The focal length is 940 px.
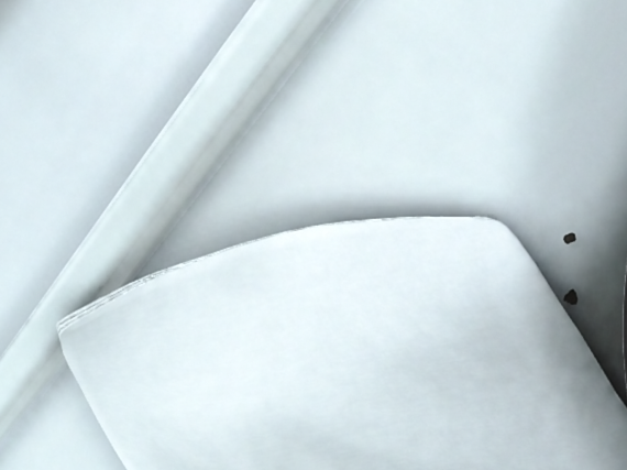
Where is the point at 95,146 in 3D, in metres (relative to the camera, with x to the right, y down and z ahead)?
(-0.074, -0.030, 0.319)

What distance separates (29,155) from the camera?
0.326m

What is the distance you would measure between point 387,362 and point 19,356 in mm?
125

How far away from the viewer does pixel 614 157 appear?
28.0 cm

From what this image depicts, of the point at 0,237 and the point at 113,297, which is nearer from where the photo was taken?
the point at 113,297

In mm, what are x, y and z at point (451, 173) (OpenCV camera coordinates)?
(43, -19, 292)

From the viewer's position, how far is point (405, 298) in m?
0.287

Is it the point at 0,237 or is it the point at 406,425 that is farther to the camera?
the point at 0,237

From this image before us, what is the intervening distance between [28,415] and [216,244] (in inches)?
4.25

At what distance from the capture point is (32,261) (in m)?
0.339

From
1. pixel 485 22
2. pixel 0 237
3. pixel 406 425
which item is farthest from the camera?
pixel 0 237

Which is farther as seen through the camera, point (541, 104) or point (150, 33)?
point (150, 33)

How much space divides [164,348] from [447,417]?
3.73 inches

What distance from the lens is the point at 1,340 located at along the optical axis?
354mm

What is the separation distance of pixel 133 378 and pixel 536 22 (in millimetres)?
172

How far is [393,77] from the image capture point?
0.941 ft

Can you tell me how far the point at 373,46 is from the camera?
0.285 meters

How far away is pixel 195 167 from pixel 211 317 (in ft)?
0.161

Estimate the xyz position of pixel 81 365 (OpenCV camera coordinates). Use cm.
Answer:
(-7.8, 4.4, 31.3)

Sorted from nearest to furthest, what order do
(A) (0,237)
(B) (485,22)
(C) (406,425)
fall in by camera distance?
1. (B) (485,22)
2. (C) (406,425)
3. (A) (0,237)

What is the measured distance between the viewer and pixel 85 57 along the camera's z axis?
310 millimetres

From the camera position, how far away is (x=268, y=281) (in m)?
0.290

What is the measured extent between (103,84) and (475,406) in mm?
160
